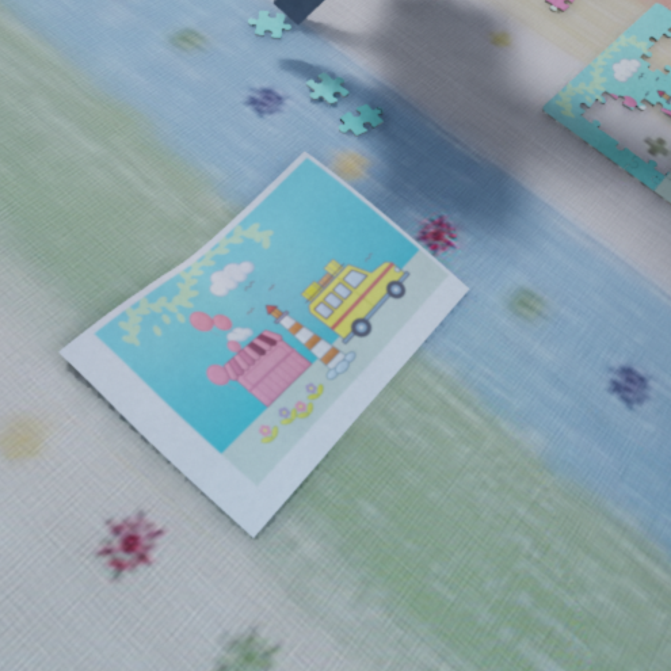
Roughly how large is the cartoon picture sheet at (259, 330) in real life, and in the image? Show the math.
Real size ≈ 15.0 cm
Opposite edges: (154, 446), (374, 205)
Apparent size = √((374 − 154)² + (446 − 205)²) = 326 px
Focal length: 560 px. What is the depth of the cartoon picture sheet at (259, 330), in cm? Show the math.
Depth = focal length × real size ÷ apparent size = 560 × 15.0 ÷ 326 = 25.8 cm
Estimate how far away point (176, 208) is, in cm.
27.1
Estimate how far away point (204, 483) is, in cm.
21.9
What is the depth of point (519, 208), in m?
0.301
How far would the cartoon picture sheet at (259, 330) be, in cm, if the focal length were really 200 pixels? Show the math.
Depth = focal length × real size ÷ apparent size = 200 × 15.0 ÷ 326 = 9.2 cm
